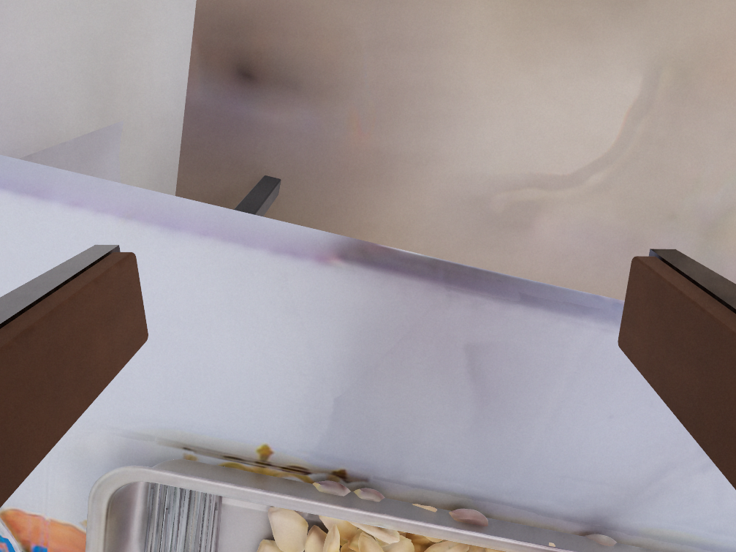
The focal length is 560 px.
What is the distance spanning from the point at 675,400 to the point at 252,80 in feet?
3.624

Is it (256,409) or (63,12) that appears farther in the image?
(63,12)

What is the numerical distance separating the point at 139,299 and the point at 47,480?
17.47 inches

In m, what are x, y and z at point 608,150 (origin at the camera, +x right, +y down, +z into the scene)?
(0.476, -0.249, 1.103)

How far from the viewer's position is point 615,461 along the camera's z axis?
41.8cm

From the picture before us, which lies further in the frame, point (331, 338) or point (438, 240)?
point (438, 240)

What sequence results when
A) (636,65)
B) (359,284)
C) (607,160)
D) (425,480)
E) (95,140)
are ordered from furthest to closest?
(607,160), (636,65), (95,140), (425,480), (359,284)

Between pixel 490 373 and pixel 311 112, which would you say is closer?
pixel 490 373

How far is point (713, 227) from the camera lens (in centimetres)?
115.7

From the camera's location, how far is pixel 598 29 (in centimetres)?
102.0

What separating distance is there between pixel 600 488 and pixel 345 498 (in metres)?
0.196

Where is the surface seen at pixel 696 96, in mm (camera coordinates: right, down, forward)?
(626, -342, 1060)

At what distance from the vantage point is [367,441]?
1.368ft

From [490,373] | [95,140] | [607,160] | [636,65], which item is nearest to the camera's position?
[490,373]

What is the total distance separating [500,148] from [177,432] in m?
0.881

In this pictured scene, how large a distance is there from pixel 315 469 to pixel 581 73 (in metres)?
0.929

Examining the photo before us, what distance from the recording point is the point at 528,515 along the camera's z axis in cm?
44.0

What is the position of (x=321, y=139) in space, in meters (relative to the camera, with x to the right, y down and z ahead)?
(-0.092, -0.272, 1.109)

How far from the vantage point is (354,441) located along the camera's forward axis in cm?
41.7

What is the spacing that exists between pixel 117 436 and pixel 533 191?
0.938m

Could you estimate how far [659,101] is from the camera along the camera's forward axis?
106.5cm

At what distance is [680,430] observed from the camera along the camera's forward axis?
1.332ft

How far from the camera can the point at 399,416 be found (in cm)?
40.7
